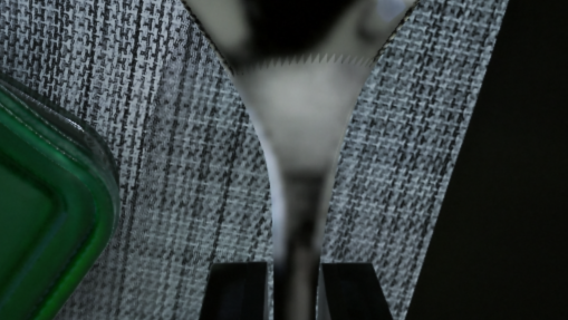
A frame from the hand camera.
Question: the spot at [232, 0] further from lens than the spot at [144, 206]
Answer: no

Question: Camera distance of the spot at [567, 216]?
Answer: ~0.205 metres

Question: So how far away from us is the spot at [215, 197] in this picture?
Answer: ~0.201 metres

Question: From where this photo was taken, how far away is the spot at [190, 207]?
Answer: ~0.202 metres

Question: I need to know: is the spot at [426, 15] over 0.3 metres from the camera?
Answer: no

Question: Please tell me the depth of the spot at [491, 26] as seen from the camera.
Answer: ~0.183 metres

